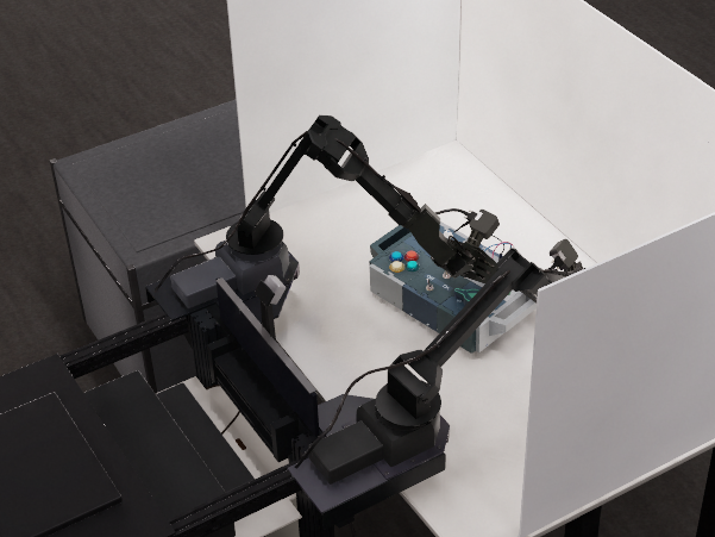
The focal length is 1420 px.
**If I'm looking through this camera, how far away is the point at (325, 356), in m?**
3.04

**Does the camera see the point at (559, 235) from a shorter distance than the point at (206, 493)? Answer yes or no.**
no

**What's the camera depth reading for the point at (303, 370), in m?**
3.01

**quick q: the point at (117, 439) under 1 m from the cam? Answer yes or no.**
no

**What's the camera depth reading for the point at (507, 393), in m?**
2.94

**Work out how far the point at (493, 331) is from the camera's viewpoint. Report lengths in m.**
3.00

